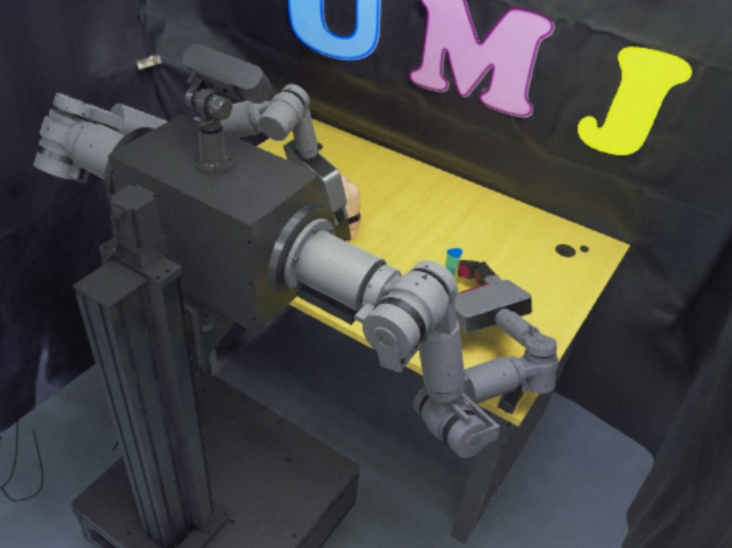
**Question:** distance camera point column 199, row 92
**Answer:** roughly 109 cm

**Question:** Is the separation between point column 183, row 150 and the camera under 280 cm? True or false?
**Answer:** true

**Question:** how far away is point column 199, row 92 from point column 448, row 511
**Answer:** roughly 159 cm

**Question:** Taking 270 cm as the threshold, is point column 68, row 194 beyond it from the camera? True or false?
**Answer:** false

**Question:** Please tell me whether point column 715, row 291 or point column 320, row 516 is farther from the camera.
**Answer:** point column 715, row 291

